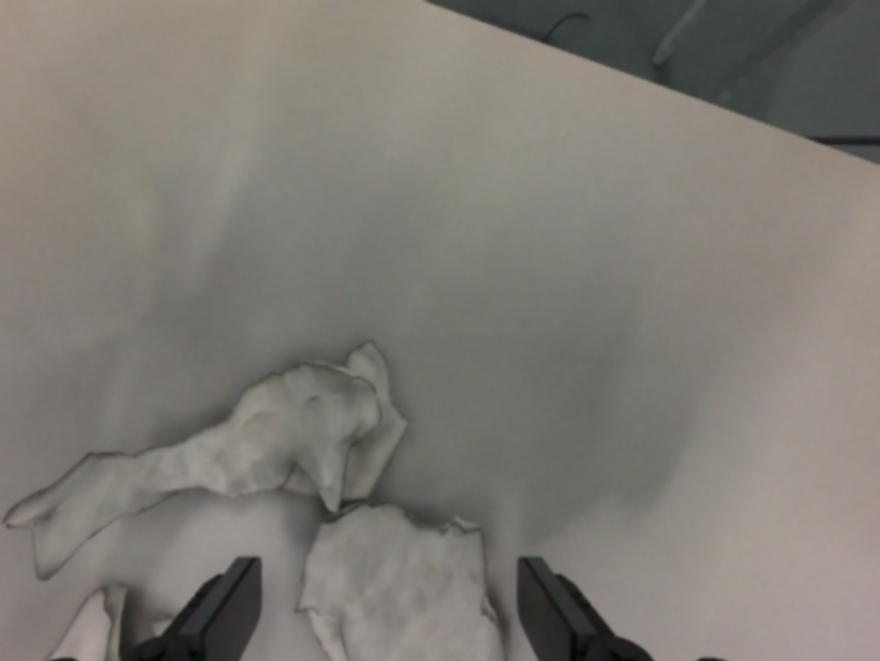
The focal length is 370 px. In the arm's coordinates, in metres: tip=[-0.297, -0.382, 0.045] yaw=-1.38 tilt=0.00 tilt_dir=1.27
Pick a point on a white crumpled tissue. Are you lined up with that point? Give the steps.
White crumpled tissue: at (373, 558)
Spot straight below the gripper: (389, 564)
Gap right in the image: about -0.006 m
Gap up in the image: about 0.000 m
Image right, in the arm's axes = (cos(yaw), sin(yaw)) = (cos(-1.38), sin(-1.38)) = (0.190, -0.982)
Image up, in the arm's axes = (-sin(yaw), cos(yaw)) = (0.982, 0.190)
Move = gap right * image right + gap up * image up = -0.006 * (0.190, -0.982) + 0.000 * (0.982, 0.190) = (-0.001, 0.006) m
Goal = tip + move = (-0.297, -0.382) + (-0.001, 0.006) = (-0.298, -0.376) m
Distance to move = sqrt((-0.001)^2 + 0.006^2) = 0.006 m
Lined up (within 0.02 m)? 0.006 < 0.02, so yes
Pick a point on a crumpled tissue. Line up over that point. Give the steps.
Crumpled tissue: at (341, 447)
Spot straight below the gripper: (389, 564)
Gap right in the image: about -0.018 m
Gap up in the image: about 0.042 m
Image right, in the arm's axes = (cos(yaw), sin(yaw)) = (cos(-1.38), sin(-1.38)) = (0.190, -0.982)
Image up, in the arm's axes = (-sin(yaw), cos(yaw)) = (0.982, 0.190)
Move = gap right * image right + gap up * image up = -0.018 * (0.190, -0.982) + 0.042 * (0.982, 0.190) = (0.038, 0.026) m
Goal = tip + move = (-0.297, -0.382) + (0.038, 0.026) = (-0.259, -0.356) m
Distance to move = sqrt(0.038^2 + 0.026^2) = 0.046 m
Lined up before moving (within 0.02 m)? 0.046 >= 0.02, so no
